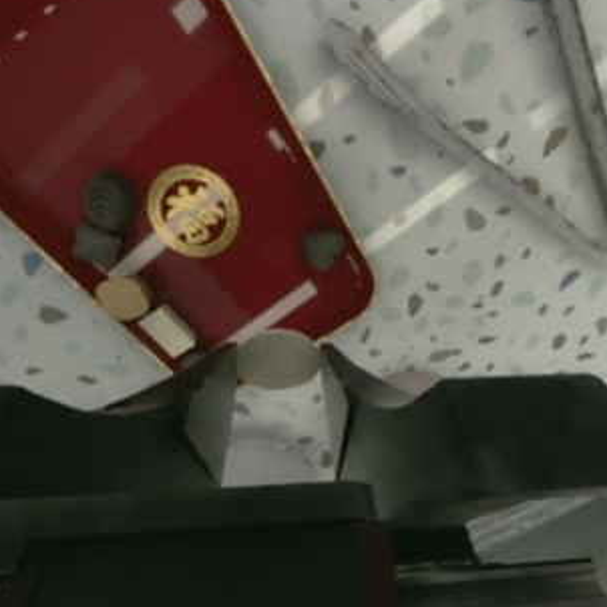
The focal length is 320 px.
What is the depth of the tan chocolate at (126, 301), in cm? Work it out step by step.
Physical size ≈ 2.8 cm
Opposite edges: (118, 277), (132, 319)
Size in the image = sqrt((132 - 118)^2 + (319 - 277)^2) = 44 px
Distance = focal length * physical size / size in the image = 320 * 2.8 / 44 = 20.4 cm
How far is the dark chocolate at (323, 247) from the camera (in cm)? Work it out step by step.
Physical size ≈ 2.7 cm
Opposite edges: (323, 229), (323, 270)
Size in the image = 270 - 229 = 41 px
Distance = focal length * physical size / size in the image = 320 * 2.7 / 41 = 21.1 cm
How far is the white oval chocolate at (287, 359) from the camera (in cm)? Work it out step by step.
Physical size ≈ 3.8 cm
Opposite edges: (237, 359), (321, 359)
Size in the image = 321 - 237 = 84 px
Distance = focal length * physical size / size in the image = 320 * 3.8 / 84 = 14.5 cm
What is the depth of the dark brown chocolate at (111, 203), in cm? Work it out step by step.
Physical size ≈ 3.4 cm
Opposite edges: (111, 170), (111, 230)
Size in the image = 230 - 170 = 60 px
Distance = focal length * physical size / size in the image = 320 * 3.4 / 60 = 18.1 cm
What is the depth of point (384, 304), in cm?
25.3
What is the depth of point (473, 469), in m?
0.032
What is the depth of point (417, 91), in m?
0.191
